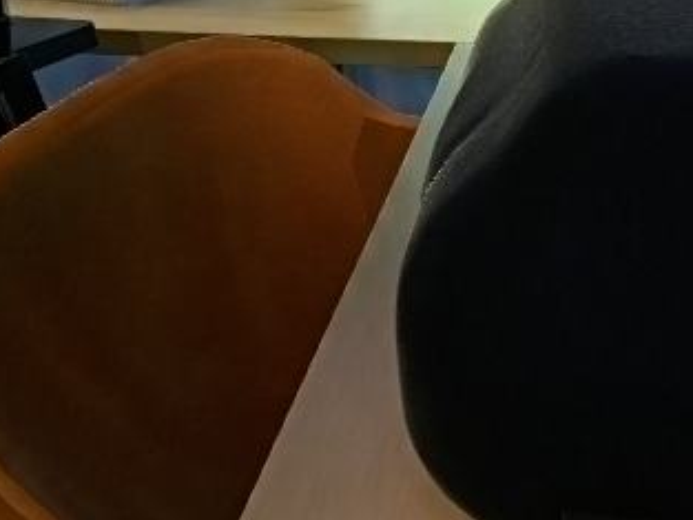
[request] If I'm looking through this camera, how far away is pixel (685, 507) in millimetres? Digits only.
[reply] 127
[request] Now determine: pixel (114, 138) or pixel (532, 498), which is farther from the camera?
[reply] pixel (114, 138)
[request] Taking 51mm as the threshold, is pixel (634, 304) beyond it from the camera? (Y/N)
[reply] Y.
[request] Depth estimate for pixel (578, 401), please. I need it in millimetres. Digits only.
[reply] 120
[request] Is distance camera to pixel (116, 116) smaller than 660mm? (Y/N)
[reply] Y.
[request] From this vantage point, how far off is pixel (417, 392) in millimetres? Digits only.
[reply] 154
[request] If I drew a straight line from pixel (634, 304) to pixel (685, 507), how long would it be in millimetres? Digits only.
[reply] 54
